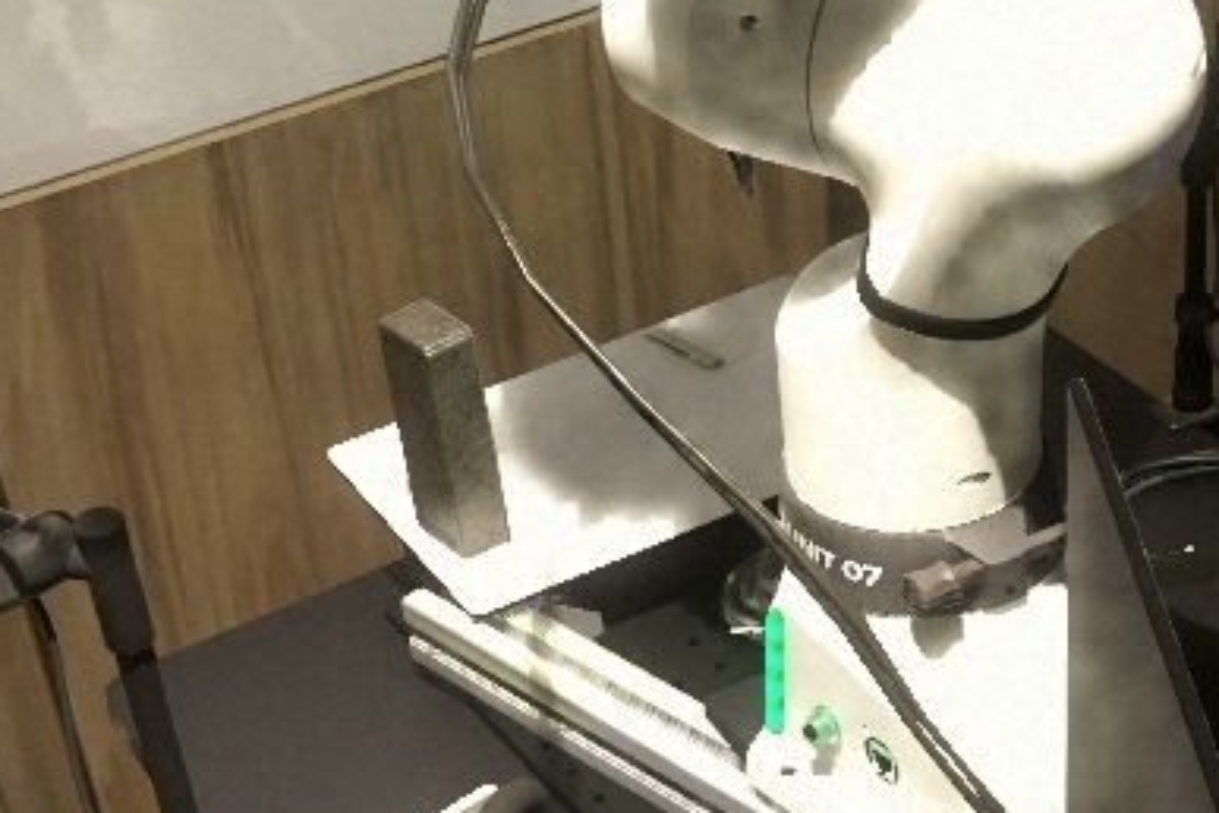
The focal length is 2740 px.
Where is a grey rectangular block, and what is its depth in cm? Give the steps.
Position in the image: (439, 411)
Edges: (418, 299), (470, 557)
Size in pixels = sqrt((470 - 418)^2 + (557 - 299)^2) = 263 px
Physical size ≈ 13.4 cm
Distance = focal length * physical size / size in pixels = 2740 * 13.4 / 263 = 139.6 cm
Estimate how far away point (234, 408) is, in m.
1.75
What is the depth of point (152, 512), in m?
1.77
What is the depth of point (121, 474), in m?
1.75
